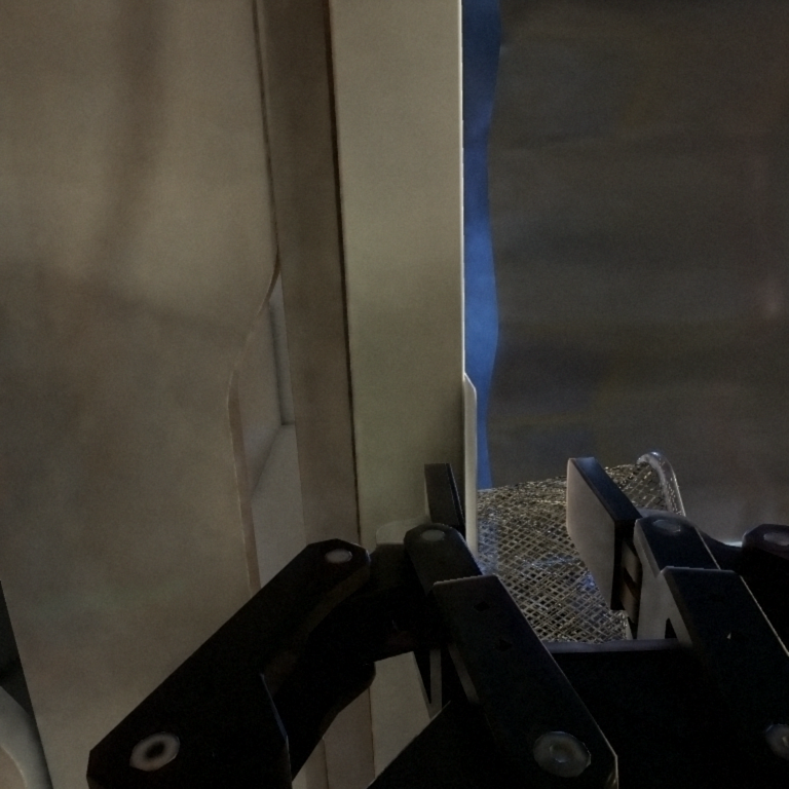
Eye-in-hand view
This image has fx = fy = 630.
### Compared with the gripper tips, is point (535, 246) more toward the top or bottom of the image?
top

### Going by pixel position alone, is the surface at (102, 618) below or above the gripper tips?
below

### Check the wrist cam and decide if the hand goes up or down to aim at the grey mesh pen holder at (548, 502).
down

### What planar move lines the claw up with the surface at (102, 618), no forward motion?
12.9 cm left, 5.7 cm down

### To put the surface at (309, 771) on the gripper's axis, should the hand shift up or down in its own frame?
down

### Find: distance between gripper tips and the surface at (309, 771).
14.4 cm

